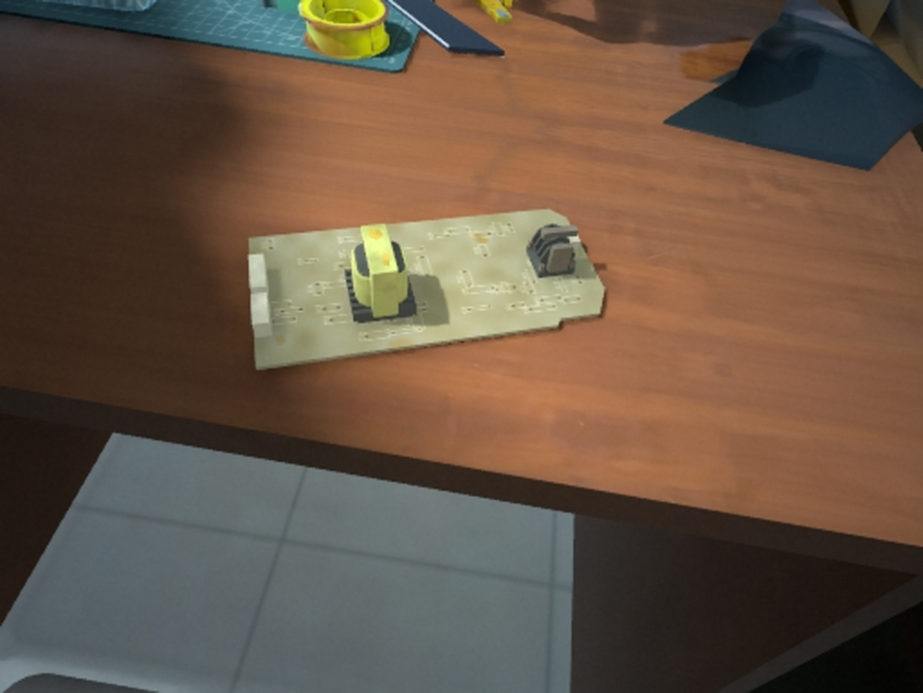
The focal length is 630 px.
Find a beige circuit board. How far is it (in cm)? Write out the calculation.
Location: (321, 298)
Opposite edges: (250, 304), (592, 267)
Apparent size = sqrt((592 - 250)^2 + (304 - 267)^2) = 344 px
Physical size ≈ 13.2 cm
Depth = focal length * physical size / apparent size = 630 * 13.2 / 344 = 24.2 cm
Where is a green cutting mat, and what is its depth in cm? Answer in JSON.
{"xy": [193, 17], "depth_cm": 36.8}
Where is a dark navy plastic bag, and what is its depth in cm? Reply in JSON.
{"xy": [851, 116], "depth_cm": 33.7}
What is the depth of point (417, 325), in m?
0.229
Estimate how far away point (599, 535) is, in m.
0.803
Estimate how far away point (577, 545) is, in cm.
92.7
